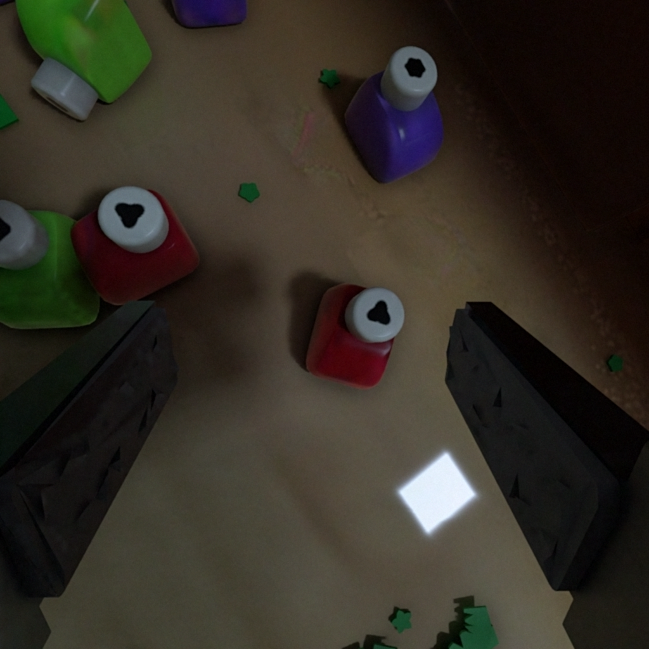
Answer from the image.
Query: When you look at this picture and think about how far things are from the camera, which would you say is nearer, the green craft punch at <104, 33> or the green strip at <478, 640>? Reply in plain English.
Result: The green craft punch is closer.
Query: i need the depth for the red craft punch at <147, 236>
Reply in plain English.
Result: Approximately 102 mm.
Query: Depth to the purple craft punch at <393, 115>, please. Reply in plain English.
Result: Depth: 128 mm.
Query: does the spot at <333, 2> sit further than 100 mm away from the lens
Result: Yes
